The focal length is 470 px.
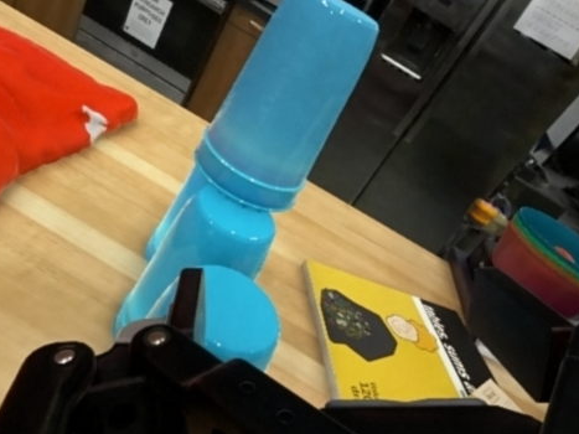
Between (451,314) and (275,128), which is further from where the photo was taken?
(451,314)

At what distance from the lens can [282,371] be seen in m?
0.360

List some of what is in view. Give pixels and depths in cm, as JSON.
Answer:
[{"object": "green bowl", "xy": [573, 272], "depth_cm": 50.1}, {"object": "light blue cup", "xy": [294, 48], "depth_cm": 23.9}]

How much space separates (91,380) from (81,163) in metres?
0.374

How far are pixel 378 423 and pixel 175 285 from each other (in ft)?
0.435

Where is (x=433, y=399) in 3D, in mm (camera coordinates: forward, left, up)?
(95, -27, -34)

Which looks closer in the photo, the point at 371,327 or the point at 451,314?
the point at 371,327

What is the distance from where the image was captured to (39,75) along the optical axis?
46.5cm

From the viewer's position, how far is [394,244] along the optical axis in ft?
2.057

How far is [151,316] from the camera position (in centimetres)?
20.5

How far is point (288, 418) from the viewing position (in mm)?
77

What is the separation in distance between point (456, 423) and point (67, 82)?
0.508 meters

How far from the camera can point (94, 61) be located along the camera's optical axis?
0.607 metres

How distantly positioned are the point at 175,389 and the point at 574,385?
0.071 meters

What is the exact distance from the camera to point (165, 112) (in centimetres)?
59.4

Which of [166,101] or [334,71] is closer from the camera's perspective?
[334,71]

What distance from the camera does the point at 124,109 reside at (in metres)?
0.491

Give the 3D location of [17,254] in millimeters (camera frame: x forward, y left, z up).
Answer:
(313, 188, -26)
